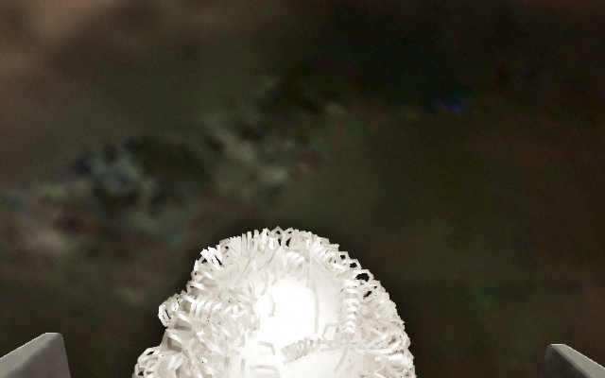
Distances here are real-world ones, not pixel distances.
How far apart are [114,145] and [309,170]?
0.047m

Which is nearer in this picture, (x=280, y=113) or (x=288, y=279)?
(x=288, y=279)

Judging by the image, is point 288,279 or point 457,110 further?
point 457,110

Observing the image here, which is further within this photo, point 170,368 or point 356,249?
point 356,249

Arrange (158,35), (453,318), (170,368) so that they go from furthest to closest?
(158,35) > (453,318) > (170,368)

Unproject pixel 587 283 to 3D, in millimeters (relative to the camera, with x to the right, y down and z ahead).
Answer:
(65, 21, 142)

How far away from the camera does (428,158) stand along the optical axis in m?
0.150

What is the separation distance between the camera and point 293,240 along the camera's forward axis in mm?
127

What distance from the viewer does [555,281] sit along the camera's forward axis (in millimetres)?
142

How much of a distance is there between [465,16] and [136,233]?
10.0 cm

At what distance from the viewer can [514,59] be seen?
0.159 meters

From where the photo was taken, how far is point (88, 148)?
149mm

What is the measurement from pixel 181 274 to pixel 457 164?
0.070m

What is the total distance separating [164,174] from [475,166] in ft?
0.245

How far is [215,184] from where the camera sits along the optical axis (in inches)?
5.79

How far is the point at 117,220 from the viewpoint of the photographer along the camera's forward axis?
144 mm

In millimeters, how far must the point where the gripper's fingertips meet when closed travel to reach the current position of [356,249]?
38

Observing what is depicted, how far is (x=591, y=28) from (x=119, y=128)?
0.405 feet

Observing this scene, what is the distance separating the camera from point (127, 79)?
0.508 feet

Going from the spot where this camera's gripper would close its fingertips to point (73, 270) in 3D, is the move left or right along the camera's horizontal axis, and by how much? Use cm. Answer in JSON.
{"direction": "left", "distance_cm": 5.2}

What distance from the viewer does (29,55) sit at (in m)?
0.156

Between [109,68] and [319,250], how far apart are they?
7.3 cm

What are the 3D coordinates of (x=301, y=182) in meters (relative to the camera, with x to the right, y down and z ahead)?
(0.000, -0.001, 0.148)

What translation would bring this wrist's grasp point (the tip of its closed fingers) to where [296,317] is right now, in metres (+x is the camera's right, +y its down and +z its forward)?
(-0.002, -0.007, 0.007)

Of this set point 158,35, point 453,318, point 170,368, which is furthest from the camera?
point 158,35

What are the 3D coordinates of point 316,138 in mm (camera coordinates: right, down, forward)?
(3, -12, 151)
